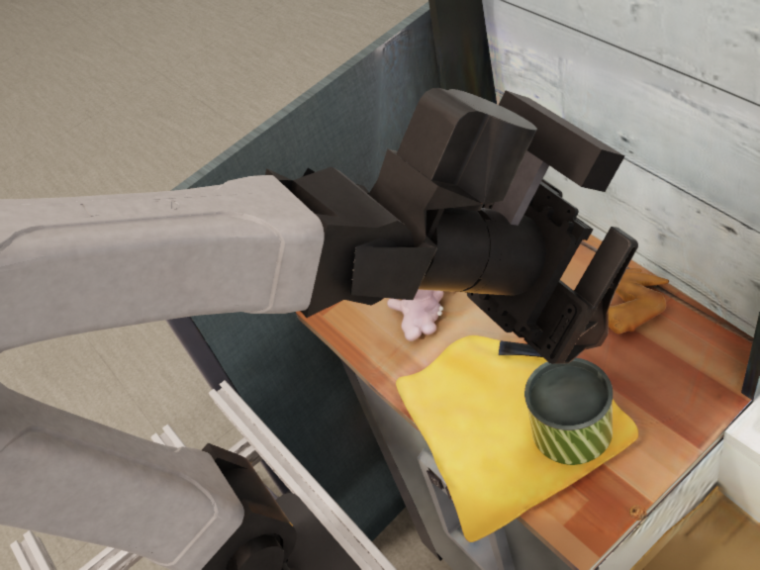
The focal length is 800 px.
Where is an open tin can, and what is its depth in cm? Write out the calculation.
Location: (573, 414)
Edges: (529, 418), (612, 405)
Size in pixels = √((612 − 529)² + (418 − 405)²) = 84 px
Physical size ≈ 6.4 cm
Depth = focal length × physical size ÷ size in pixels = 800 × 6.4 ÷ 84 = 61.0 cm
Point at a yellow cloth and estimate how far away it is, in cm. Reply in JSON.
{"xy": [456, 418], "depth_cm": 69.8}
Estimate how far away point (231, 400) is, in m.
0.763
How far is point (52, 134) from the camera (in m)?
2.236
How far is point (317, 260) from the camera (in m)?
0.413
